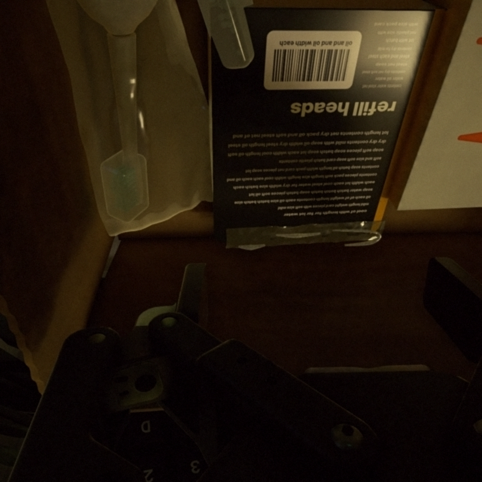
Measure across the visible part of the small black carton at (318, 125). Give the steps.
Physical span ≈ 8.3 cm
Edge pixels: (209, 125), (410, 125)
Apparent span = 410 - 209 = 201 px
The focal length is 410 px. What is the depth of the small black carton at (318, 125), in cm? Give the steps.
Depth = focal length × physical span / apparent span = 410 × 8.3 / 201 = 16.9 cm
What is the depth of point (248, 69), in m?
0.147
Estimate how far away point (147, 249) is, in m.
0.210
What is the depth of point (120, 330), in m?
0.174
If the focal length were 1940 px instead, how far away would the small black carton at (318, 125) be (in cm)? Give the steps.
Depth = focal length × physical span / apparent span = 1940 × 8.3 / 201 = 80.1 cm
